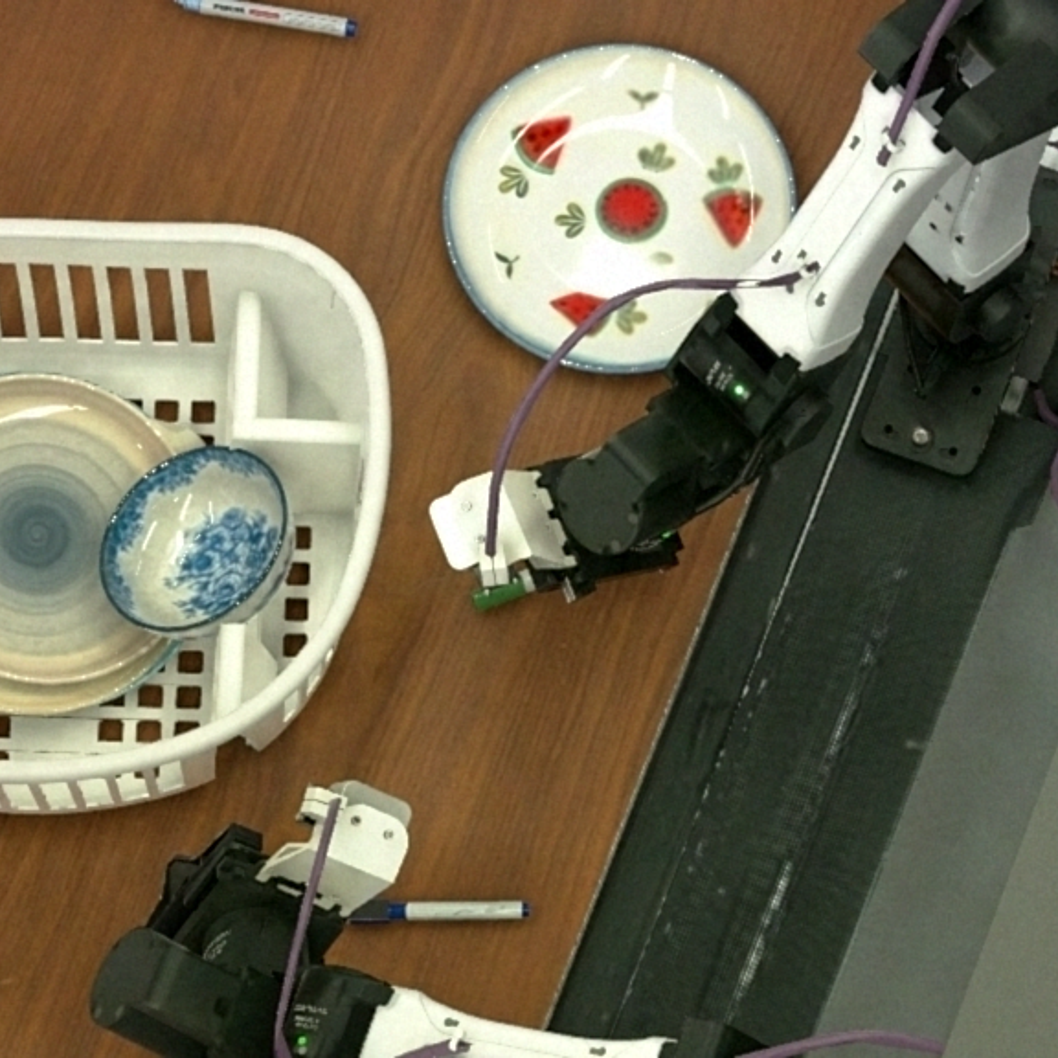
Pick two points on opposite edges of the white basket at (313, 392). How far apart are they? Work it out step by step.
True span ≈ 34.3 cm
Edge pixels: (56, 220), (56, 813)
Span in pixels = 813 - 220 = 593 px
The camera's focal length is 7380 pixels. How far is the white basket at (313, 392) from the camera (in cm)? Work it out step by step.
Distance = focal length · true span / span in pixels = 7380 · 34.3 / 593 = 426.9 cm
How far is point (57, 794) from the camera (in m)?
4.24
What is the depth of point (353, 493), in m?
4.27
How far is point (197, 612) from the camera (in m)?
4.22
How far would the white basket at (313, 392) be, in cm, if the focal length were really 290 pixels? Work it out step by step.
Distance = focal length · true span / span in pixels = 290 · 34.3 / 593 = 16.8 cm
